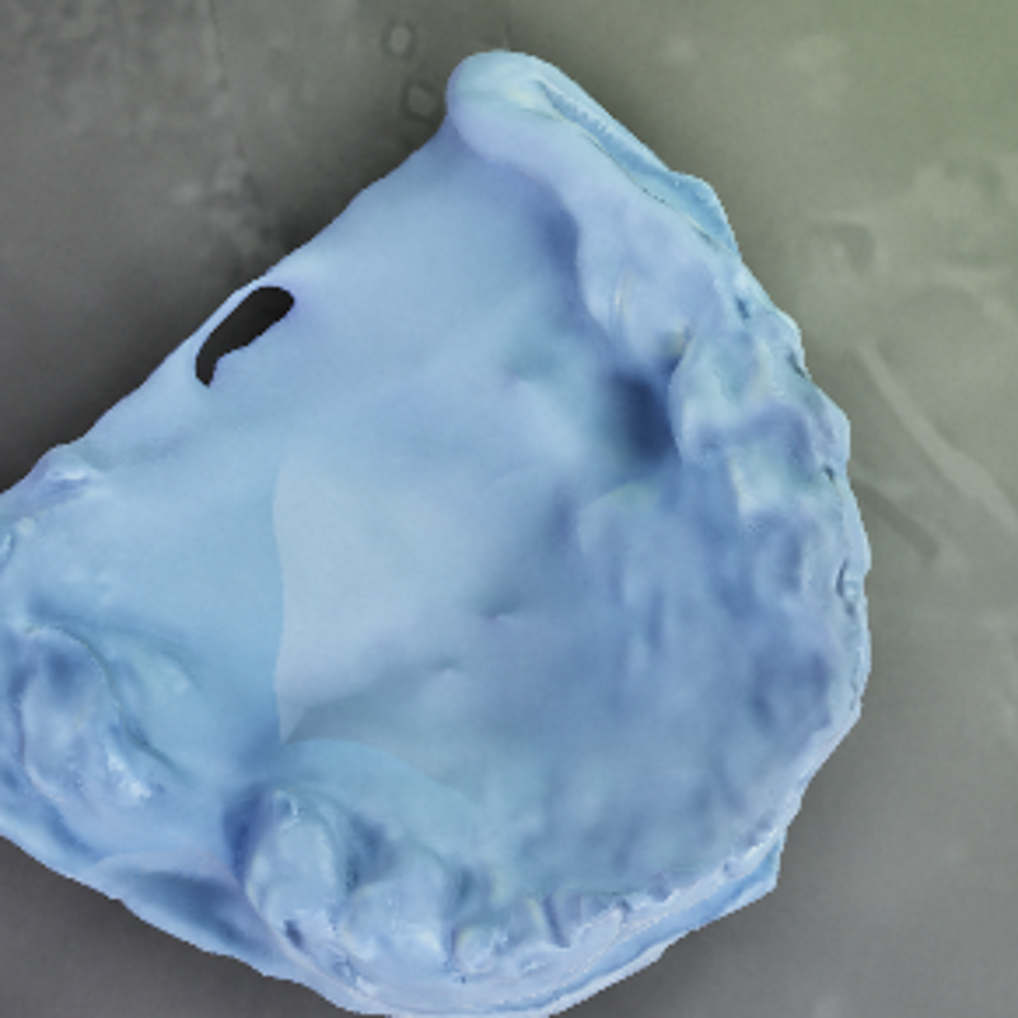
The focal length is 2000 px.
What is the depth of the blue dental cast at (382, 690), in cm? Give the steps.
Actual size ≈ 6.4 cm
Edge pixels: (137, 916), (786, 318)
Size in pixels = √((786 − 137)² + (916 − 318)²) = 882 px
Distance = focal length × actual size ÷ size in pixels = 2000 × 6.4 ÷ 882 = 14.5 cm
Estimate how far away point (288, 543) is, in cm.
15.4
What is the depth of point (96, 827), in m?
0.142
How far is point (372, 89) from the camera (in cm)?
17.4
